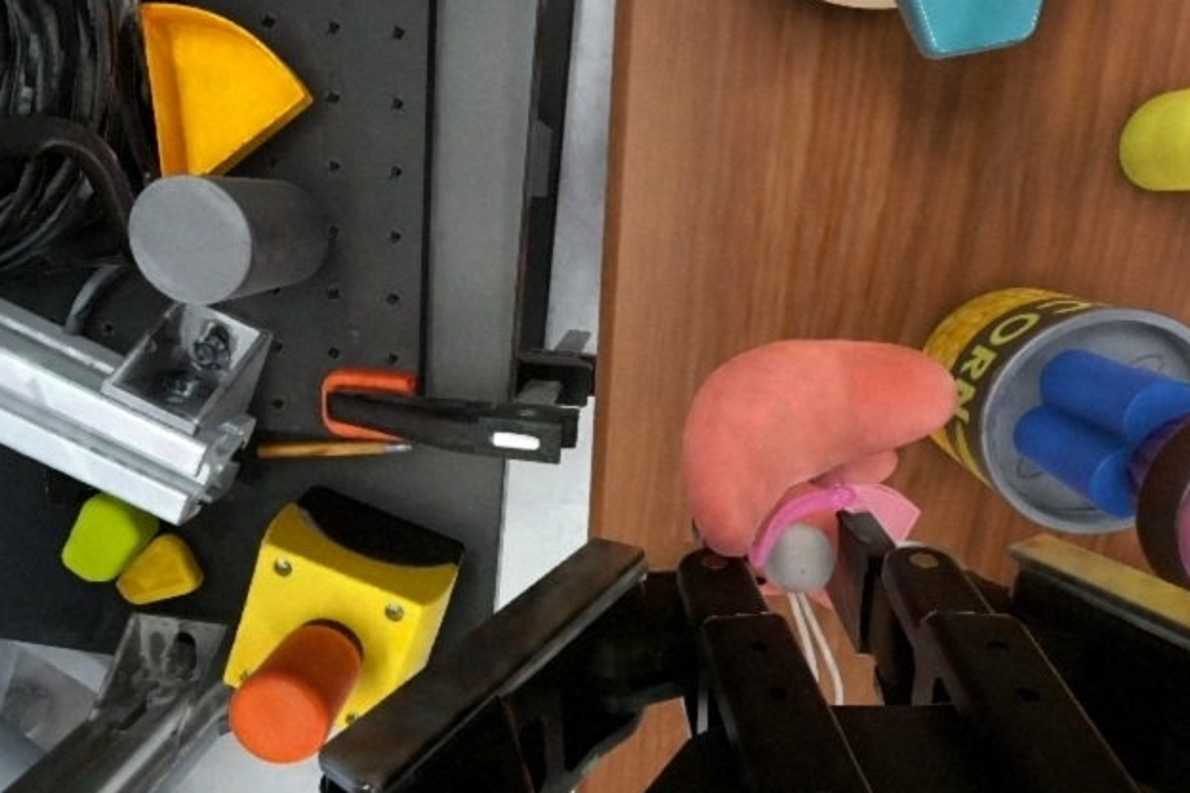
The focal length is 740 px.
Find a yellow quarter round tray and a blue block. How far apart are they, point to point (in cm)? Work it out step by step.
Yellow quarter round tray: pixel (220, 101), depth ≈ 28.7 cm
Blue block: pixel (1091, 397), depth ≈ 18.8 cm
Offset in the image plane ≈ 29.4 cm
Depth offset = 28.7 - 18.8 = 9.9 cm
Distance = sqrt(offset in the image plane^2 + depth offset^2) = sqrt(29.4^2 + 9.9^2) = 31.0 cm
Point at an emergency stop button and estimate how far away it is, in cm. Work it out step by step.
Pixel: (332, 624)
Edges: (290, 764), (376, 507)
Size in the image = sqrt((376 - 290)^2 + (764 - 507)^2) = 271 px
Physical size ≈ 11.2 cm
Depth = focal length * physical size / size in the image = 740 * 11.2 / 271 = 30.6 cm
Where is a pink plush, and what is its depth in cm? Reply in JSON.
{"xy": [796, 403], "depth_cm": 13.1}
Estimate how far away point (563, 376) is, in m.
0.37
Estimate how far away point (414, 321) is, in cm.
31.1
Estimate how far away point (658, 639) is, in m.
0.12
